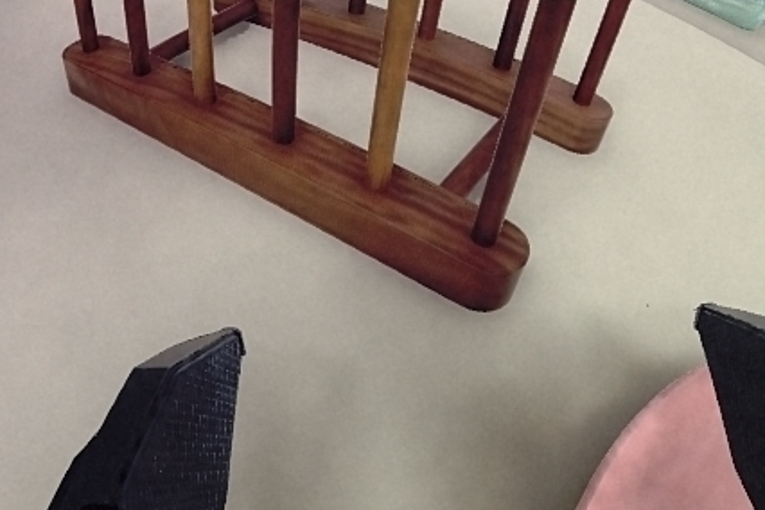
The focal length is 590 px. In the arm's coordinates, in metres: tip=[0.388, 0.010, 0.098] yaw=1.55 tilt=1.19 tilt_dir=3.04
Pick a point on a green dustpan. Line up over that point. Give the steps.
Green dustpan: at (742, 6)
Going straight down, the gripper lands at: (430, 454)
Error right in the image ≈ 0.254 m
Error up in the image ≈ 0.368 m
Image right, in the arm's axes = (cos(yaw), sin(yaw)) = (cos(1.55), sin(1.55)) = (0.021, 1.000)
Image up, in the arm's axes = (-sin(yaw), cos(yaw)) = (-1.000, 0.021)
Move = error right × image right + error up × image up = 0.254 × (0.021, 1.000) + 0.368 × (-1.000, 0.021) = (-0.363, 0.262) m
Goal = tip + move = (0.388, 0.010) + (-0.363, 0.262) = (0.025, 0.272) m
Length of the move = √((-0.363)² + 0.262²) = 0.448 m
Lined up before moving (within 0.02 m)? 0.448 ≥ 0.02, so no
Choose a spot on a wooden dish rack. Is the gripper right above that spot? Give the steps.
Wooden dish rack: at (430, 248)
Going straight down, the gripper lands at: (430, 454)
Error right in the image ≈ -0.002 m
Error up in the image ≈ 0.056 m
Image right, in the arm's axes = (cos(yaw), sin(yaw)) = (cos(1.55), sin(1.55)) = (0.021, 1.000)
Image up, in the arm's axes = (-sin(yaw), cos(yaw)) = (-1.000, 0.021)
Move = error right × image right + error up × image up = -0.002 × (0.021, 1.000) + 0.056 × (-1.000, 0.021) = (-0.056, -0.001) m
Goal = tip + move = (0.388, 0.010) + (-0.056, -0.001) = (0.332, 0.009) m
Length of the move = √((-0.056)² + (-0.001)²) = 0.056 m
Lined up (within 0.02 m)? 0.056 ≥ 0.02, so no
